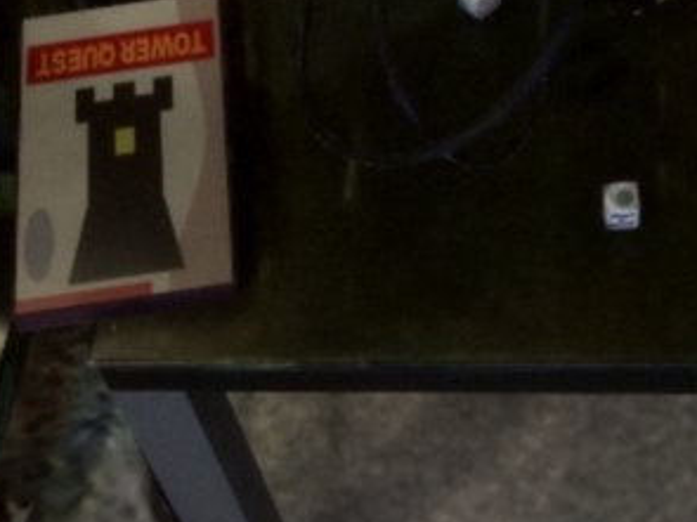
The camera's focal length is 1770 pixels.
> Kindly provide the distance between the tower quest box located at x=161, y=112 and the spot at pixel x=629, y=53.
233 mm
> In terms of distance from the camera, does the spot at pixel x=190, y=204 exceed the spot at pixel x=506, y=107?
yes
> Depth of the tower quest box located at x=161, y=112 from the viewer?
876 mm
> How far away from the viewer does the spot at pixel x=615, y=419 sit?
1194 mm
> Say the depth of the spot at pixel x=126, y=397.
860 mm
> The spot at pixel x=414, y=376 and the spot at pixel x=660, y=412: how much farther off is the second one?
374 mm
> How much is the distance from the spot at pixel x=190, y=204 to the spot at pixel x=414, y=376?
135 mm
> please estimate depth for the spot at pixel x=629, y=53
872 mm
